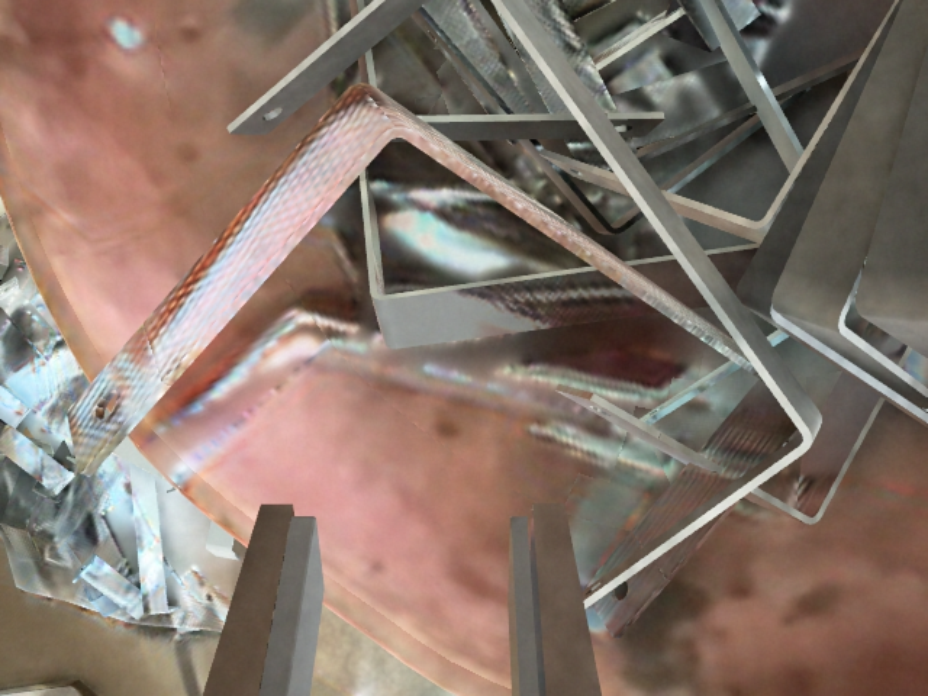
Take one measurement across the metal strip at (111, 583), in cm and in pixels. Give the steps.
Real size ≈ 5.2 cm
Endpoints: (79, 565), (141, 601)
Size in pixels = √((141 - 79)² + (601 - 565)²) = 72 px
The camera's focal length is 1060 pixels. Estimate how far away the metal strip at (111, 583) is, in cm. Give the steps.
Depth = focal length × real size / size in pixels = 1060 × 5.2 / 72 = 76.6 cm
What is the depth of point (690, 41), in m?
0.33
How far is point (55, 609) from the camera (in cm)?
92.8
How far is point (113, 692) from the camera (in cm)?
92.0
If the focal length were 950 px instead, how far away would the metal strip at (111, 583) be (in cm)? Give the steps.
Depth = focal length × real size / size in pixels = 950 × 5.2 / 72 = 68.6 cm
